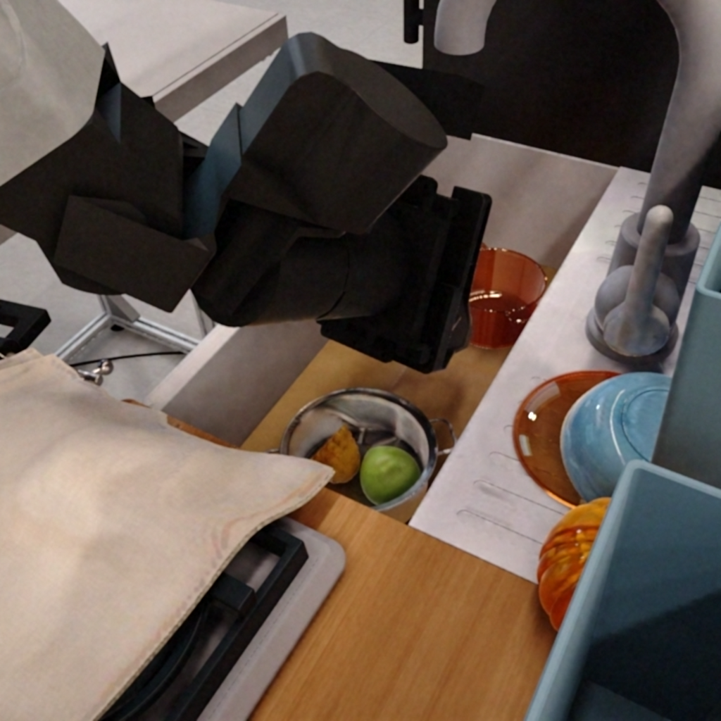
Prompt: how far behind pixel [662, 615], depth-wise, is the faucet lever at [634, 323]?
Response: 0.147 m

Prompt: How far back from pixel [591, 679] is pixel [239, 242] along the optical axis?
Response: 0.077 m

Prompt: Tell me the distance from the viewpoint to pixel [167, 229].
Response: 0.282 m

Prompt: In this image, is pixel [7, 659] over 0.1 m away from the camera?
Response: Yep

